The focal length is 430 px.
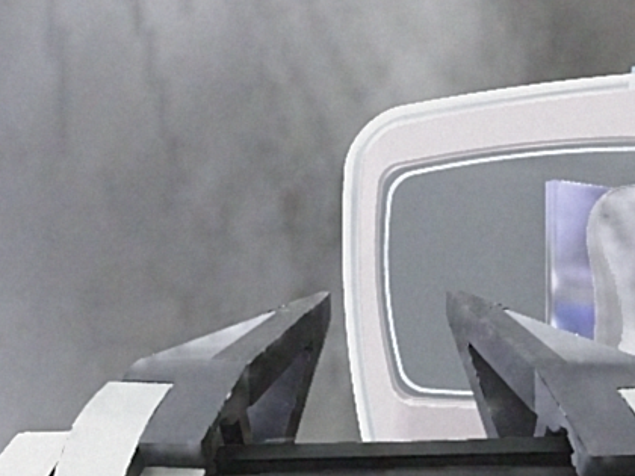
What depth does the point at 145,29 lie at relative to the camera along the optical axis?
0.790 ft

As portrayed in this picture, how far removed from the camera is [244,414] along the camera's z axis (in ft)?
0.295

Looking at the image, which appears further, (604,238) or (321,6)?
(321,6)

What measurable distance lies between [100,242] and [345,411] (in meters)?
0.161

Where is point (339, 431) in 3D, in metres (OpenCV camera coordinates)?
(0.013, 0.106, 0.234)

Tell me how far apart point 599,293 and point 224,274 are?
18.4cm

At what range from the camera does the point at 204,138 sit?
23.8 centimetres

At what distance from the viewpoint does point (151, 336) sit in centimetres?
24.8

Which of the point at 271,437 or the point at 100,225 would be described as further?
the point at 100,225

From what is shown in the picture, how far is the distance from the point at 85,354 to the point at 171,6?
19.2 cm

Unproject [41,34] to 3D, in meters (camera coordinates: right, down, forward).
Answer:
(-0.142, -0.106, 0.250)

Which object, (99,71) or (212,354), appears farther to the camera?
(99,71)

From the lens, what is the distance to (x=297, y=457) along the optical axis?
81mm

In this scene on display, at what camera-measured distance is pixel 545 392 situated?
0.254ft

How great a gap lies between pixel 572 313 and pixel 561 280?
0.054ft

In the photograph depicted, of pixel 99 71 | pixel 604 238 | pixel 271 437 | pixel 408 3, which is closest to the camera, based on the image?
pixel 271 437

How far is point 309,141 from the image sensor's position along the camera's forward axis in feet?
0.754

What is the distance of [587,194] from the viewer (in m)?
0.188

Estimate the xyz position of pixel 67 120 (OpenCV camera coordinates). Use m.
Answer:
(-0.131, -0.062, 0.250)

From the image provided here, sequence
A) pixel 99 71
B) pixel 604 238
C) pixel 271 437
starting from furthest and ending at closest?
pixel 99 71
pixel 604 238
pixel 271 437

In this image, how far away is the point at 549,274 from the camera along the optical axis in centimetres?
20.1

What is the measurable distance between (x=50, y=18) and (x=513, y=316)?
270 mm

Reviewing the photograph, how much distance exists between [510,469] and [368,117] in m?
0.184
